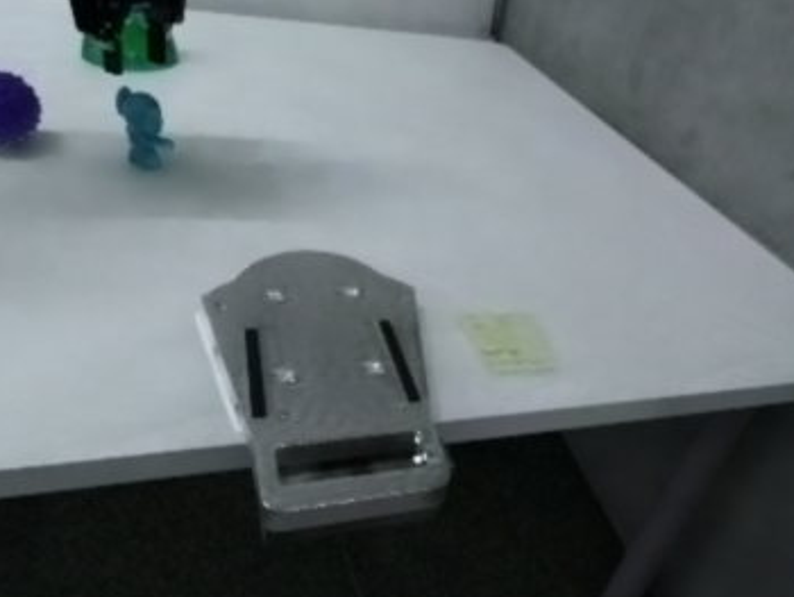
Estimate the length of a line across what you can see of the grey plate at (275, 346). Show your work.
Real size ~ 14.9 cm
Edge pixels: (234, 413), (426, 370)
Size in pixels = sqrt((426 - 234)**2 + (413 - 370)**2) = 197 px
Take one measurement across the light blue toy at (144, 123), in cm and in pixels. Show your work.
Real size ~ 9.2 cm
Edge pixels: (137, 91), (154, 170)
Size in pixels = sqrt((154 - 137)**2 + (170 - 91)**2) = 81 px
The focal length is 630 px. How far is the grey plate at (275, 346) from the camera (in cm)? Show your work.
Depth = focal length * real size / size in pixels = 630 * 14.9 / 197 = 47.6 cm
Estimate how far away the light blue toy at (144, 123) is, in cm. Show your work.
Depth = focal length * real size / size in pixels = 630 * 9.2 / 81 = 71.6 cm
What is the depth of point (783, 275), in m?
0.79
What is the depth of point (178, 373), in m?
0.48
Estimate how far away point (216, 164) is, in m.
0.79
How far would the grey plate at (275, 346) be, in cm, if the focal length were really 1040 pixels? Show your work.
Depth = focal length * real size / size in pixels = 1040 * 14.9 / 197 = 78.7 cm
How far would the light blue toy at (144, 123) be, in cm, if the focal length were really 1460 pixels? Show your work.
Depth = focal length * real size / size in pixels = 1460 * 9.2 / 81 = 165.8 cm
